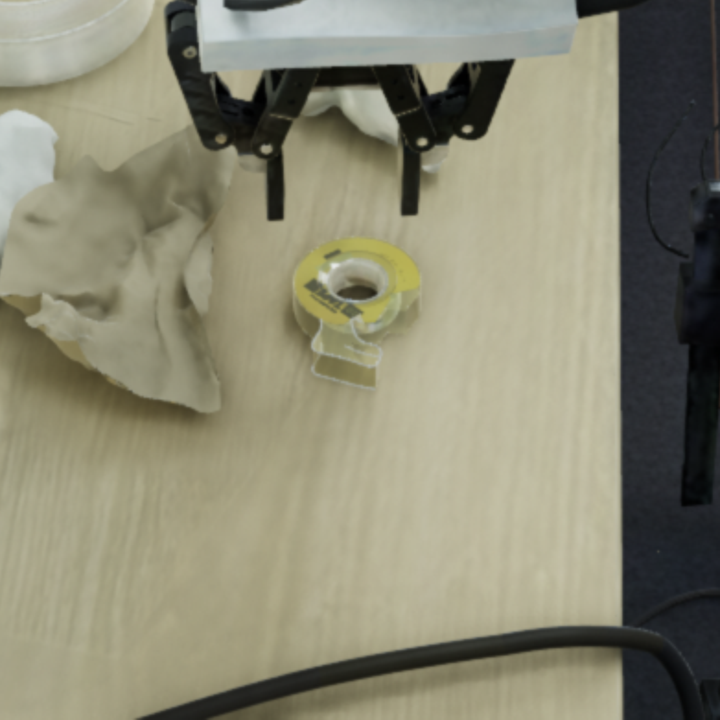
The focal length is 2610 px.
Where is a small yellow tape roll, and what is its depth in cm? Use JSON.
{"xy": [347, 325], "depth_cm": 111.8}
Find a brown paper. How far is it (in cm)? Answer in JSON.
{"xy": [67, 251], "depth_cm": 114.5}
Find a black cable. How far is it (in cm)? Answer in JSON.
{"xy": [255, 696], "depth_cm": 97.1}
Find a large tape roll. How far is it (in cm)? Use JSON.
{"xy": [41, 35], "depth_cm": 124.0}
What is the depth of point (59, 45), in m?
1.245
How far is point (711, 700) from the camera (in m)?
1.139
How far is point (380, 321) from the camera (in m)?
1.132
